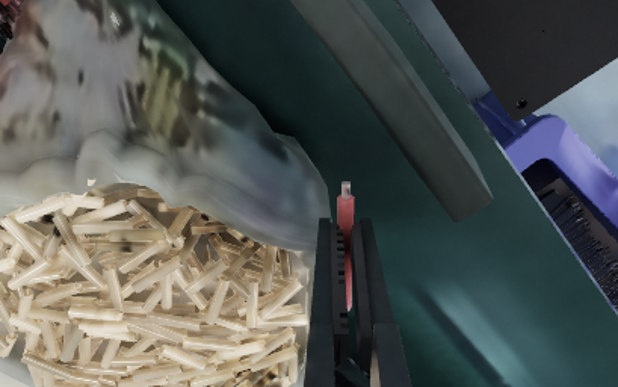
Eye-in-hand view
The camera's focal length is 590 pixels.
<question>Tell me the distance from the viewpoint to pixel [392, 58].
1: 21.8 cm 2: 71.8 cm 3: 12.0 cm 4: 39.5 cm</question>
<answer>1</answer>
<question>Depth estimate for pixel [293, 151], please.
1: 25.0 cm 2: 46.2 cm</question>
<answer>1</answer>
<question>I need to know if pixel [58, 76] is closer than 50 cm to the camera.
1: No 2: Yes</question>
<answer>2</answer>
<question>distance camera pixel [163, 269]
1: 43.7 cm 2: 22.0 cm</question>
<answer>2</answer>
